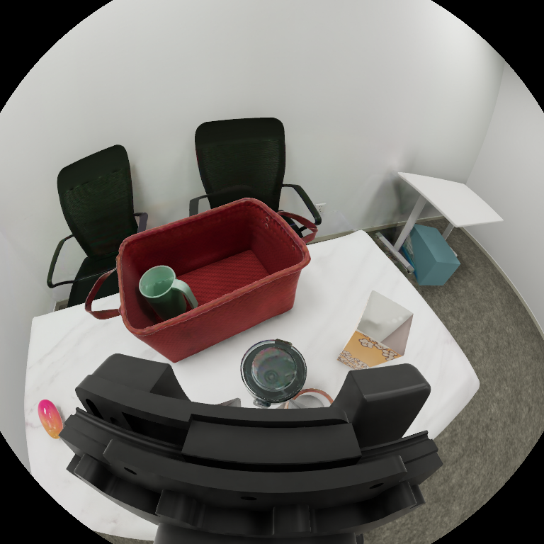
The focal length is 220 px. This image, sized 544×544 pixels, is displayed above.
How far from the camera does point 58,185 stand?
2.087ft

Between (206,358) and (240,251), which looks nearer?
(206,358)

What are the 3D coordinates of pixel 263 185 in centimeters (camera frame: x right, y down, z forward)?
(-4.5, -43.6, 104.2)

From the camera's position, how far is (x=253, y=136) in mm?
921

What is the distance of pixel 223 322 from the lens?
15.57 inches

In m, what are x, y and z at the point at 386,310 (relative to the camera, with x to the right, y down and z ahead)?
(0.213, 0.072, 0.362)

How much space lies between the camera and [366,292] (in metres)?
0.569

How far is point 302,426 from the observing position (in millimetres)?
32

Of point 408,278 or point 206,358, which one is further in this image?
point 408,278

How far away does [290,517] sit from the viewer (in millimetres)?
18

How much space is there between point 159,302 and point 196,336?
108 millimetres

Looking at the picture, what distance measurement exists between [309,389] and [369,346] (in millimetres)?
138

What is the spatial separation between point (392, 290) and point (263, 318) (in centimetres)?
39.5

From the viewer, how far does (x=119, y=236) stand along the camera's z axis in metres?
0.922

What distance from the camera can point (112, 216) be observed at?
83.3cm

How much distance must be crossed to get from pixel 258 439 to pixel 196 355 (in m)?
0.460

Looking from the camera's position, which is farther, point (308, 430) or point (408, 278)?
point (408, 278)
